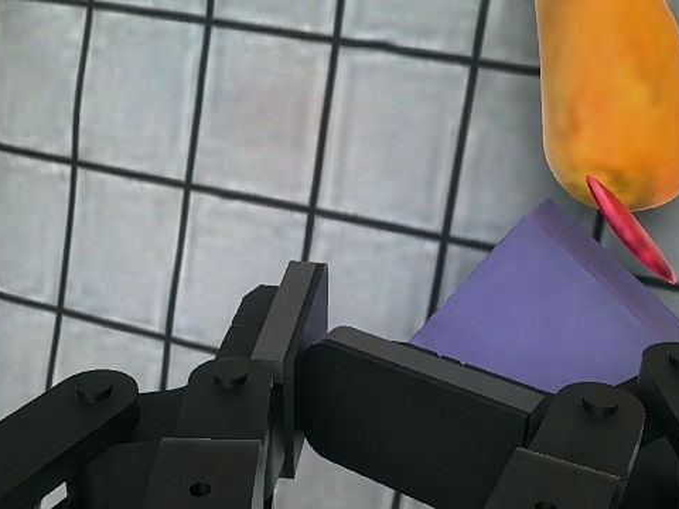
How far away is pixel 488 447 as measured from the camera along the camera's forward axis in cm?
13.5

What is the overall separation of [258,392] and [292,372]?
0.43 inches

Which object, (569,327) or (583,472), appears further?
(569,327)

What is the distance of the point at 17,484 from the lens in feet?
0.372

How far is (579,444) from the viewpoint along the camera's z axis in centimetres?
12.3

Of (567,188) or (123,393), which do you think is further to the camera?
(567,188)

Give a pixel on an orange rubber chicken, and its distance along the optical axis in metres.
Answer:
(635, 51), 0.191 metres

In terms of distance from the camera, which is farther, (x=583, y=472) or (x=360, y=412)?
(x=360, y=412)

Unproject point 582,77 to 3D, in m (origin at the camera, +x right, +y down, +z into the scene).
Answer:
(0.049, -0.036, 0.194)

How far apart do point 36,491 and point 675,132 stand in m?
0.145

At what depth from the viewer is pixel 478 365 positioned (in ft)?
0.679

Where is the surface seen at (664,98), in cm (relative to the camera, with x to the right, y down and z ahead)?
(6.6, -3.2, 19.4)

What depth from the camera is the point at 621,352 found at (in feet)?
0.650

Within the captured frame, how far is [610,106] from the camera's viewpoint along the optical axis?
19.3cm

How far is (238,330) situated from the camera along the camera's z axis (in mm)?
157

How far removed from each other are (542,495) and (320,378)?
51 millimetres

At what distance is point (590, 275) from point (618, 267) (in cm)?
3.8

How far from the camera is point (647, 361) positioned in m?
0.142
